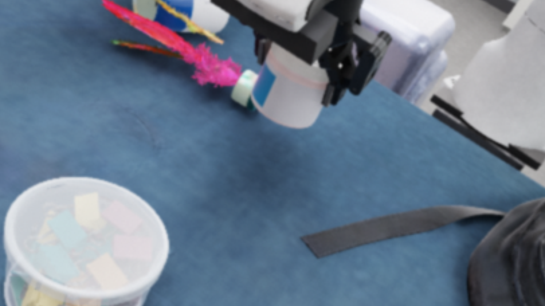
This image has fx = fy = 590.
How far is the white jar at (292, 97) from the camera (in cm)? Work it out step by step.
Real size ≈ 6.9 cm
Opposite edges: (257, 76), (319, 113)
Size in the image = √((319 − 257)² + (113 − 76)²) = 72 px
Distance = focal length × real size / size in the image = 590 × 6.9 / 72 = 56.5 cm
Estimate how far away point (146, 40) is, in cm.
68.5
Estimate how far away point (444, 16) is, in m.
1.016
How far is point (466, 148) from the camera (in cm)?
76.2
